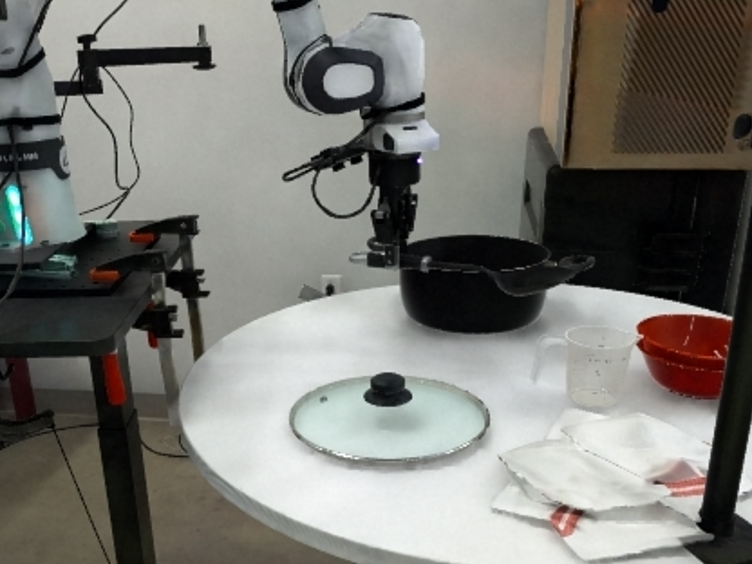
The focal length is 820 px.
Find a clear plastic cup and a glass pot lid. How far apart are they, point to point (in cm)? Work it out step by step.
Clear plastic cup: pixel (606, 351), depth ≈ 99.9 cm
Glass pot lid: pixel (404, 413), depth ≈ 98.0 cm
Difference in the image plane ≈ 25.8 cm
Depth difference = 99.9 - 98.0 = 1.9 cm
Straight-line distance = √(difference in the image plane² + depth difference²) = √(25.8² + 1.9²) = 25.9 cm
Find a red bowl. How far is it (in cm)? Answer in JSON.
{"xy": [702, 389], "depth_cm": 102.9}
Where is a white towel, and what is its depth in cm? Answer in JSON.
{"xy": [602, 485], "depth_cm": 80.8}
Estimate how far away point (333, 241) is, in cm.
240.6
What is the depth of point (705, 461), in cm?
87.4
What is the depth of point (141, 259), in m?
1.066
